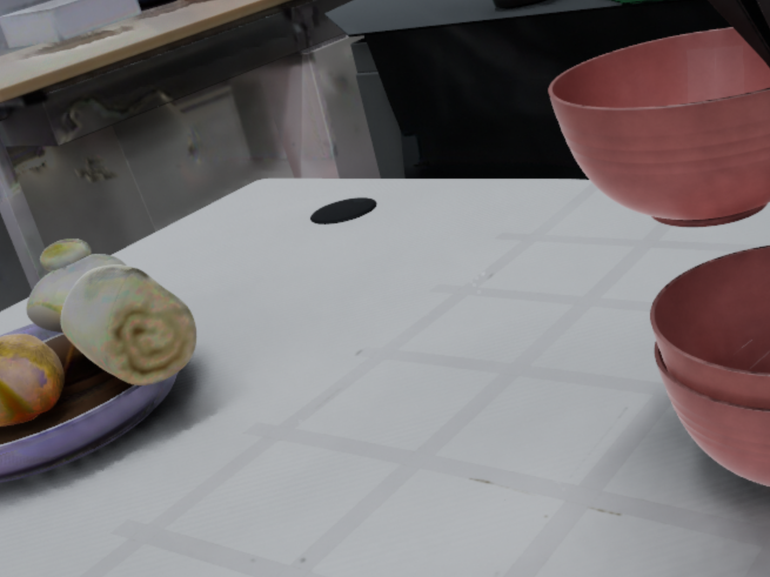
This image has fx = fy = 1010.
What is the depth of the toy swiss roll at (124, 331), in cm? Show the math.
Real size ≈ 5.7 cm
Edges: (99, 366), (159, 285)
Size in pixels = √((159 - 99)² + (366 - 285)²) = 101 px
Depth = focal length × real size / size in pixels = 1010 × 5.7 / 101 = 57.0 cm
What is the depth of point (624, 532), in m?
0.41
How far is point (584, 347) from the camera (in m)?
0.56
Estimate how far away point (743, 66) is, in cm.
43.9
